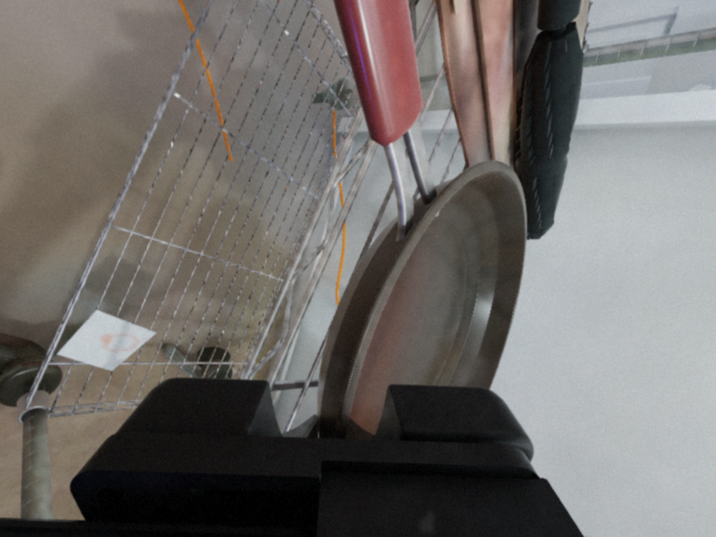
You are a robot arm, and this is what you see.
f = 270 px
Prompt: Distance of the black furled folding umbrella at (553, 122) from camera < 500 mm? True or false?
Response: True

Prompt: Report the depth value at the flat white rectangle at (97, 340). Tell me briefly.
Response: The camera is 426 mm from the flat white rectangle at (97, 340).

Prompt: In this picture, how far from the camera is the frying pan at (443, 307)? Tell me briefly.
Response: Estimated at 253 mm.

